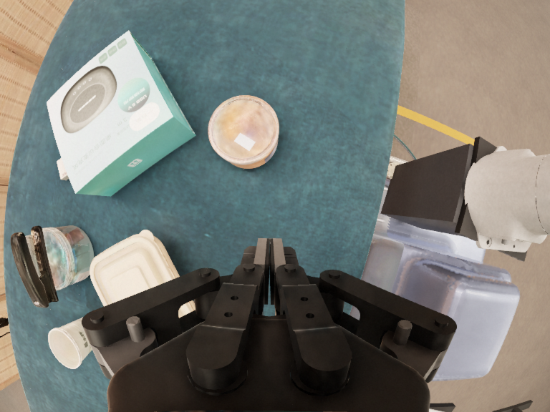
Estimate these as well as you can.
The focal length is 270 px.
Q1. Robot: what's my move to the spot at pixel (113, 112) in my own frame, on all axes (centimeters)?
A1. 19.0 centimeters left / 11.0 centimeters up / 15.4 centimeters forward.

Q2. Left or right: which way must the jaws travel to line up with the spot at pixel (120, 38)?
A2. Left.

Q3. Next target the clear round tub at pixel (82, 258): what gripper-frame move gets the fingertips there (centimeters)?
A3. 29.3 centimeters left / 9.5 centimeters down / 17.4 centimeters forward.

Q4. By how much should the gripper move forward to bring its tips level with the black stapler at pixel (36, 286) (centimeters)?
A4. 9.5 centimeters.

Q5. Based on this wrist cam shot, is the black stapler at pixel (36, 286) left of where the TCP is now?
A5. Yes.

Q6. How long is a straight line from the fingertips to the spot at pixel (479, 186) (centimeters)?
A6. 37.0 centimeters.

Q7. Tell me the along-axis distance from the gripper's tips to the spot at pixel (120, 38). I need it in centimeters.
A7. 18.1 centimeters.

